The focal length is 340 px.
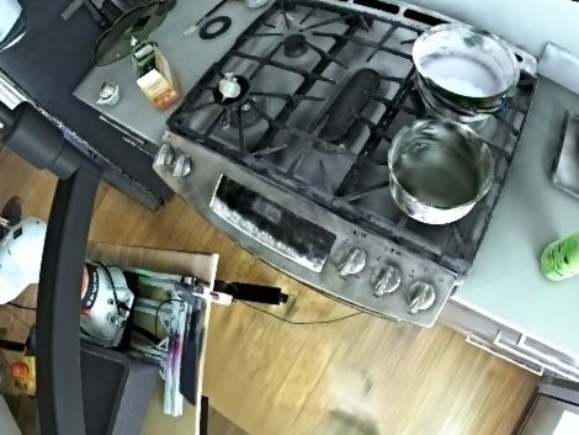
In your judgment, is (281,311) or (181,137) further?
(281,311)

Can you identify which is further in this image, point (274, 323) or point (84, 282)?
point (274, 323)

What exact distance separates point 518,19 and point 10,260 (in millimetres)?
1213

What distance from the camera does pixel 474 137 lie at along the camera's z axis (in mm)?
494

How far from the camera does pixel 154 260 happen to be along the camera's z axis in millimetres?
927

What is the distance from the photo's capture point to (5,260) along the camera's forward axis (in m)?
0.510

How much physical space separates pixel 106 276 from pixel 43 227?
0.271 m

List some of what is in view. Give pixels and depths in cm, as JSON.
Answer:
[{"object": "metal pot", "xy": [441, 157], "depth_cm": 58.6}, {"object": "green bottle", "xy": [566, 254], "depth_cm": 41.0}, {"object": "cooking pot", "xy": [469, 63], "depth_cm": 63.7}]

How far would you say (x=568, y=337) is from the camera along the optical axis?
1.463 ft

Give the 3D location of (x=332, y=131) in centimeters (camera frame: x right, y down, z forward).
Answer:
(9.1, -19.2, 72.6)

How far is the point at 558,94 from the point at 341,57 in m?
0.583

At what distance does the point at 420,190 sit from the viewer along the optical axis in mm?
576

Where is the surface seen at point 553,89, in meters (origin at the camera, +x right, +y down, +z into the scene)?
(0.643, -0.332, 0.609)

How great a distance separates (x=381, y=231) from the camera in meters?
0.611

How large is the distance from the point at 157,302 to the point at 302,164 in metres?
0.525

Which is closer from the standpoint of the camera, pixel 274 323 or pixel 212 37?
pixel 212 37

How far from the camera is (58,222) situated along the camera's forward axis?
0.183 meters

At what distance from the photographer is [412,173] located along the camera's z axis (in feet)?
1.941
